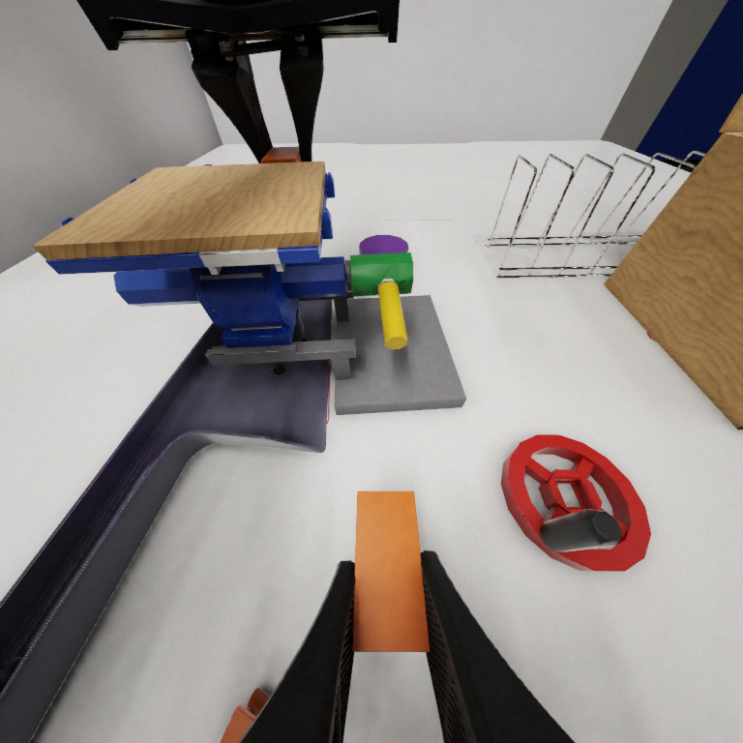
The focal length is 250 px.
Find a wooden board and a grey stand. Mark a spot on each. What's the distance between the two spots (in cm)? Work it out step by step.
Wooden board: pixel (223, 205), depth ~ 12.2 cm
Grey stand: pixel (401, 375), depth ~ 20.1 cm
Gap in the image plane ~ 12.7 cm
Depth gap = 20.1 - 12.2 = 7.9 cm
Total distance = sqrt(gap in the image plane**2 + depth gap**2) = sqrt(12.7**2 + 7.9**2) = 15.0 cm
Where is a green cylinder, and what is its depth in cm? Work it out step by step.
Location: (369, 277)
Opposite edges: (351, 276), (413, 272)
Size in the image = sqrt((413 - 351)**2 + (276 - 272)**2) = 62 px
True size ~ 4.1 cm
Distance from the camera = focal length * true size / size in the image = 250 * 4.1 / 62 = 16.5 cm
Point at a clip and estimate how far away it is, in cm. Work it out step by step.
Location: (383, 563)
Opposite edges: (355, 571), (421, 571)
Size in the image = 421 - 355 = 66 px
True size ~ 2.4 cm
Distance from the camera = focal length * true size / size in the image = 250 * 2.4 / 66 = 9.1 cm
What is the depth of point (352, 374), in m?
0.202
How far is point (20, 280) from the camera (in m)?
0.321
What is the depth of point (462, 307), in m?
0.276
